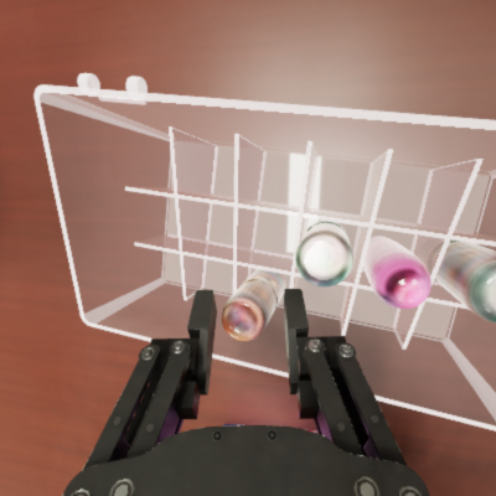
jaw tips to the surface at (460,247) forward along the tool axis (cm): 0.9
the surface at (261,294) along-axis distance ahead of gripper (cm): 0.6
distance from fingertips to the surface at (376,256) (cm): 5.6
the surface at (460,247) left-right relation to gripper: right
